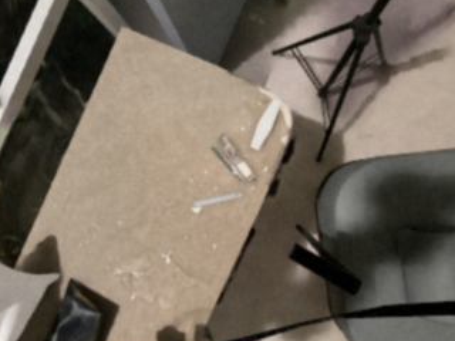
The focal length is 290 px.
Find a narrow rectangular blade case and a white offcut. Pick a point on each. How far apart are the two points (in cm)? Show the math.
Narrow rectangular blade case: at (222, 141), depth ~ 49.3 cm
White offcut: at (262, 130), depth ~ 48.2 cm
Difference across the image ~ 6.9 cm
Depth difference = 49.3 - 48.2 = 1.1 cm
Straight-line distance = sqrt(difference across the image**2 + depth difference**2) = sqrt(6.9**2 + 1.1**2) = 7.0 cm
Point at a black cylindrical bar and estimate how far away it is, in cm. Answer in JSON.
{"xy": [336, 273], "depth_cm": 41.2}
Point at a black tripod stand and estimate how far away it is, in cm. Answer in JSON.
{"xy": [366, 27], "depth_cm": 56.8}
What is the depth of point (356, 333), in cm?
73.6
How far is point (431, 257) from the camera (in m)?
0.619
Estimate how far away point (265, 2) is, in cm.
107.7
